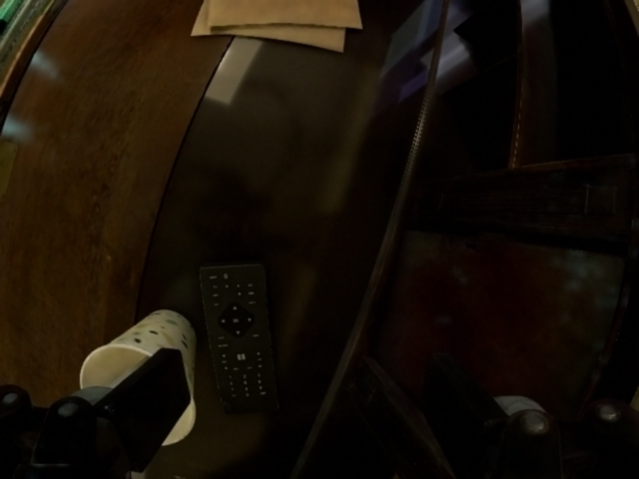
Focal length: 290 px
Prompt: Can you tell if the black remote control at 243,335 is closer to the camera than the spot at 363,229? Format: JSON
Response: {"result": true}

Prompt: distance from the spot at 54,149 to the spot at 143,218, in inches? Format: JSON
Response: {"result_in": 6.5}

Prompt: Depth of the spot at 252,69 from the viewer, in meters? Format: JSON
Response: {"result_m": 0.246}

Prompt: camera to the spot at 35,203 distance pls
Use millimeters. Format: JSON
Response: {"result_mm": 220}

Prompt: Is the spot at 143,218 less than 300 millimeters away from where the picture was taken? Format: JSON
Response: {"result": true}

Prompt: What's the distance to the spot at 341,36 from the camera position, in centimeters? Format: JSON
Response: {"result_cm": 26.0}

